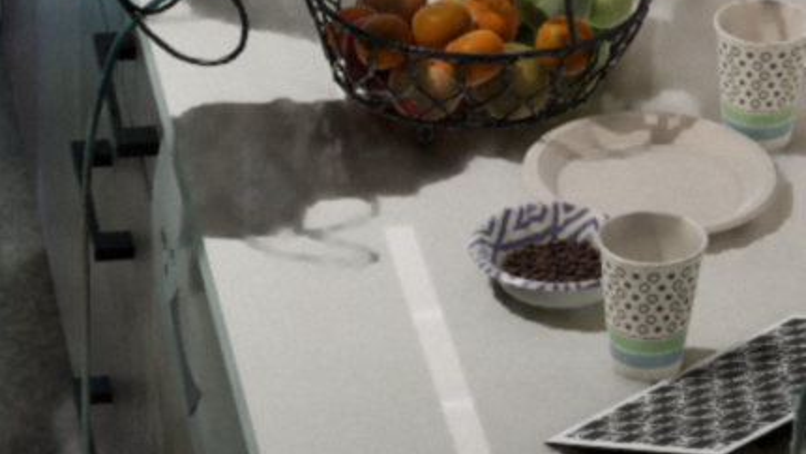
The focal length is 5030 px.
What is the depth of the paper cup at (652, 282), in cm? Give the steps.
Real size ≈ 14.1 cm
Edge pixels: (652, 210), (652, 382)
Apparent size = 382 - 210 = 172 px
Depth = focal length * real size / apparent size = 5030 * 14.1 / 172 = 412.3 cm
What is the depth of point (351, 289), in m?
4.26
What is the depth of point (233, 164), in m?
4.46
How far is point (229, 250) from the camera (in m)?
4.32
